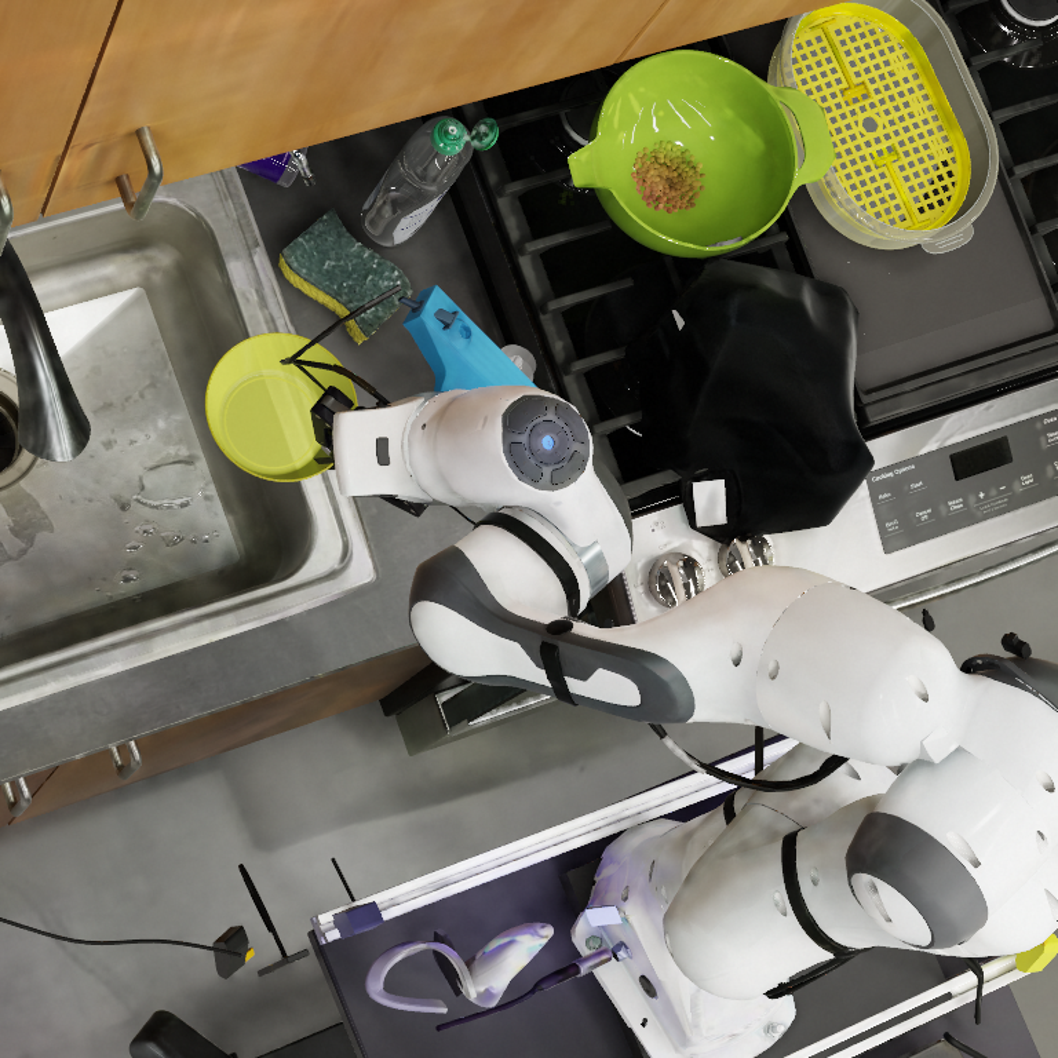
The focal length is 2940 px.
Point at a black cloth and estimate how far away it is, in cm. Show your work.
Location: (736, 350)
Opposite edges: (717, 257), (765, 535)
Span in pixels = √((765 − 717)² + (535 − 257)²) = 282 px
Physical span ≈ 25.1 cm
Depth = focal length × physical span ÷ span in pixels = 2940 × 25.1 ÷ 282 = 261.7 cm
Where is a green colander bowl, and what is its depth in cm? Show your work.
Location: (737, 149)
Opposite edges: (622, 74), (776, 220)
Span in pixels = √((776 − 622)² + (220 − 74)²) = 212 px
Physical span ≈ 18.8 cm
Depth = focal length × physical span ÷ span in pixels = 2940 × 18.8 ÷ 212 = 260.7 cm
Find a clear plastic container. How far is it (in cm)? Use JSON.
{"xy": [938, 240], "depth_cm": 267.0}
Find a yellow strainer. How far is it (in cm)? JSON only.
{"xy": [832, 17], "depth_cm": 273.9}
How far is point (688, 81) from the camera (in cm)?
264.8
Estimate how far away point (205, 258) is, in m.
2.674
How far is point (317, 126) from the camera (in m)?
2.106
